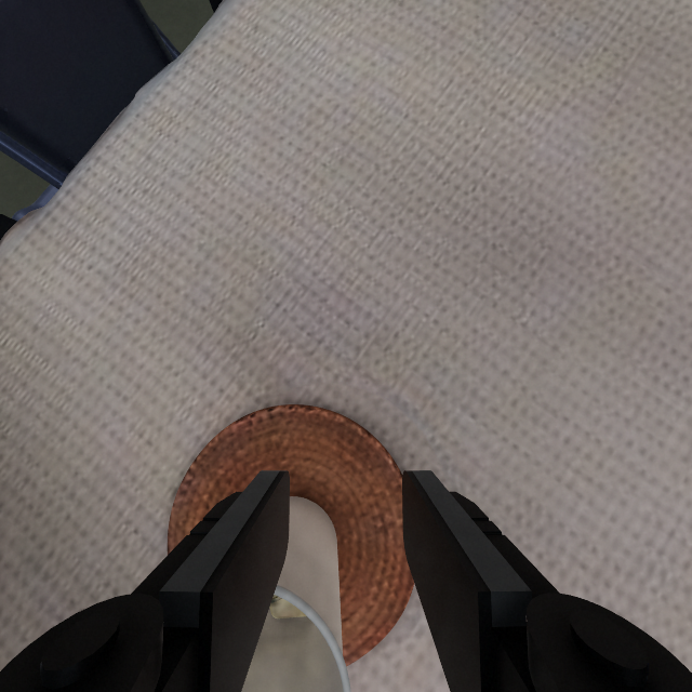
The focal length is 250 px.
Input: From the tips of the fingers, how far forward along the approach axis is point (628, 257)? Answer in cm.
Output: 10.6
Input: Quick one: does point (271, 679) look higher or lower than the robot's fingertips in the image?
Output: lower
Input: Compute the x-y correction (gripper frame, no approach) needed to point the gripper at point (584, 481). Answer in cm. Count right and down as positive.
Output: (15.3, 3.8)
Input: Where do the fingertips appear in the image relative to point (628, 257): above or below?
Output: below
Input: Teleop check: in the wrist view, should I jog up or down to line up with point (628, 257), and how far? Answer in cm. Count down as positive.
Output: -11.1
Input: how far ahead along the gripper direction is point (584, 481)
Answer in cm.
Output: 10.1
